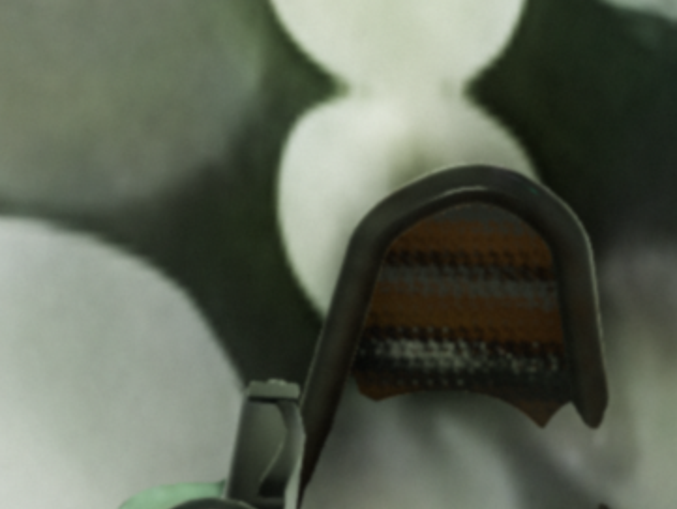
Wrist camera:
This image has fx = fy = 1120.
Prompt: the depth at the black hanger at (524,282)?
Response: The z-distance from the camera to the black hanger at (524,282) is 19.8 centimetres.

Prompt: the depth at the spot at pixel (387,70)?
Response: The z-distance from the camera to the spot at pixel (387,70) is 21.6 centimetres.

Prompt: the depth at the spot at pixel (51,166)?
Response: The z-distance from the camera to the spot at pixel (51,166) is 20.2 centimetres.

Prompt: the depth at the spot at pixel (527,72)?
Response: The z-distance from the camera to the spot at pixel (527,72) is 20.5 centimetres.

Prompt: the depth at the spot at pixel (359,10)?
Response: The z-distance from the camera to the spot at pixel (359,10) is 21.6 centimetres.

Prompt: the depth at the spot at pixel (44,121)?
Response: The z-distance from the camera to the spot at pixel (44,121) is 20.4 centimetres.

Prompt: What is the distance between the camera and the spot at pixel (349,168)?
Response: From the lens, the spot at pixel (349,168) is about 20.6 centimetres away.

